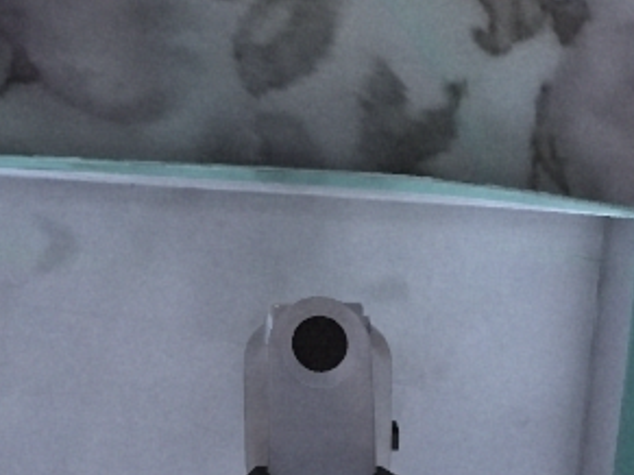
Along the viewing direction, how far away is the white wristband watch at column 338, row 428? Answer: 4.8 inches.
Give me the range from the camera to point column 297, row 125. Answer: 7.4 inches.
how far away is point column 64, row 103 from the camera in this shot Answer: 7.2 inches.
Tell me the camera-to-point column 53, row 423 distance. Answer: 8.0 inches.
